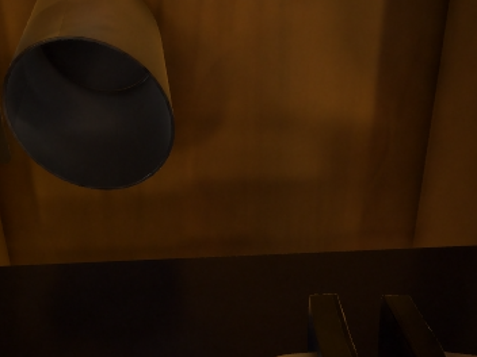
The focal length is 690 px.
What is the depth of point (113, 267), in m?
0.273
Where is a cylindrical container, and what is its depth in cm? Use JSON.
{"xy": [77, 37], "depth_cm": 26.2}
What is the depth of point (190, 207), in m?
0.397
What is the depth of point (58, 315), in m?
0.247
